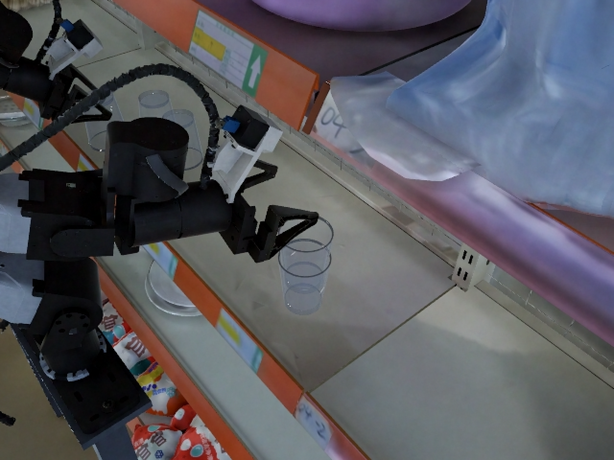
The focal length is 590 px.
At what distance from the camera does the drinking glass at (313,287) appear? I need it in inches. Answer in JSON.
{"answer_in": 28.9}
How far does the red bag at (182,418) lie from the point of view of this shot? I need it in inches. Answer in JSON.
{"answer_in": 60.4}
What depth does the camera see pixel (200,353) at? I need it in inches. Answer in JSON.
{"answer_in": 46.5}
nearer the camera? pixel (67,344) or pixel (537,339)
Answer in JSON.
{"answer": "pixel (67,344)"}
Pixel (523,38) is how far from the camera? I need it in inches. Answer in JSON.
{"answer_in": 11.7}
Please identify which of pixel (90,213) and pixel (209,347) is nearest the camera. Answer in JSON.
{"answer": "pixel (90,213)"}
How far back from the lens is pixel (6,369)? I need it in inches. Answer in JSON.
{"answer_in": 70.3}
